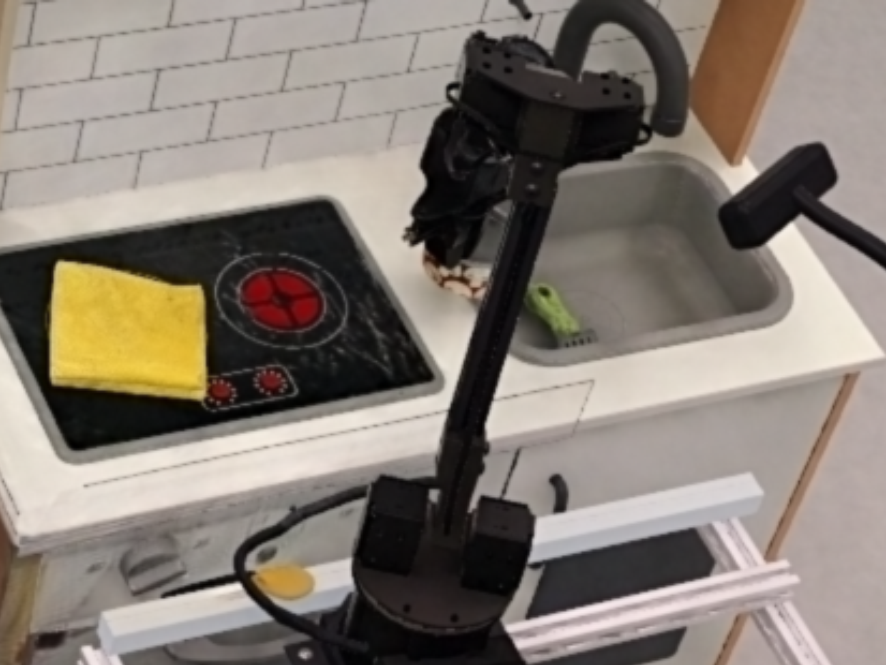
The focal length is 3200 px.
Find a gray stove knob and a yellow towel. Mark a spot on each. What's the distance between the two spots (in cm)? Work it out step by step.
Gray stove knob: pixel (161, 558), depth ≈ 206.9 cm
Yellow towel: pixel (159, 340), depth ≈ 210.9 cm
Difference across the image ≈ 14.3 cm
Depth difference = 210.9 - 206.9 = 4.0 cm
Distance = √(difference across the image² + depth difference²) = √(14.3² + 4.0²) = 14.8 cm
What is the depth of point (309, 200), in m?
2.248
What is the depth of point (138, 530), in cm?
205.7
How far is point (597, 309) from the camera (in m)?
2.339
